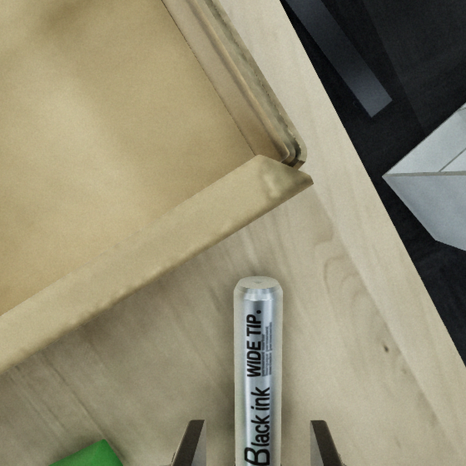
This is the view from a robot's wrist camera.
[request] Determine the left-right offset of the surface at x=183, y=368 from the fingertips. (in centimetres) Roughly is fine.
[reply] left: 4 cm
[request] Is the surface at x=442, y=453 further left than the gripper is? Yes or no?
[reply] no
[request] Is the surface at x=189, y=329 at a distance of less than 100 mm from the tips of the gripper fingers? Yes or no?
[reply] yes
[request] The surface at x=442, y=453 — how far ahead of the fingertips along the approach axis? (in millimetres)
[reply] 25 mm
